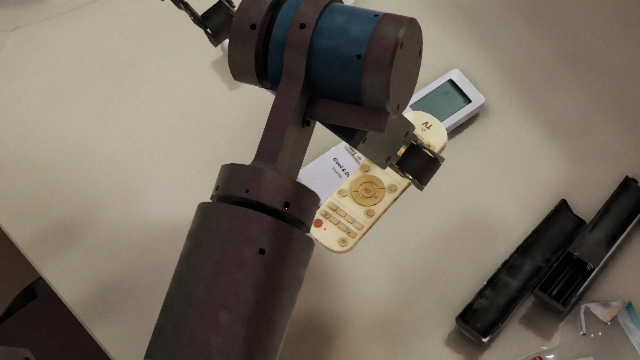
For the surface at (441, 108) and the surface at (365, 112), whose distance to the camera is larger?
Answer:
The surface at (441, 108).
How far is the surface at (387, 156) to the surface at (191, 230)? [millimetres]
Answer:
Approx. 271 millimeters.
which one closer to camera, the surface at (387, 156) or the surface at (464, 96)?
Answer:
The surface at (387, 156).
distance the surface at (365, 112) and the surface at (441, 108)
[millimetres]
Answer:
Approx. 552 millimeters.
Compute the norm of the vector from the surface at (177, 266) to the surface at (464, 96). [millimetres]
Answer:
Approx. 623 millimeters.
What depth does the camera see the surface at (177, 266) at? [millimetres]
Answer:
Approx. 819 millimeters.
How far does the camera sit from the surface at (191, 230)? [millimetres]
Answer:
Approx. 822 millimeters.
